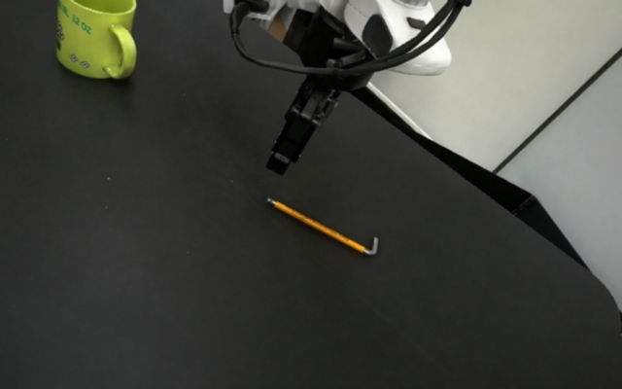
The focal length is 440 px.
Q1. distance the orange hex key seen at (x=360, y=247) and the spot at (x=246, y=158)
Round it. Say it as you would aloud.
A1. Eight inches

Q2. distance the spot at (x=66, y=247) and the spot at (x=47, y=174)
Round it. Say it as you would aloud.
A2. Four inches

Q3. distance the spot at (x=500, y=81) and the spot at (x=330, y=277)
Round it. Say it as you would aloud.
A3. Forty-one inches

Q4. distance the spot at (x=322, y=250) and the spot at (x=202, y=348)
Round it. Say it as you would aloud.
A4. Eight inches

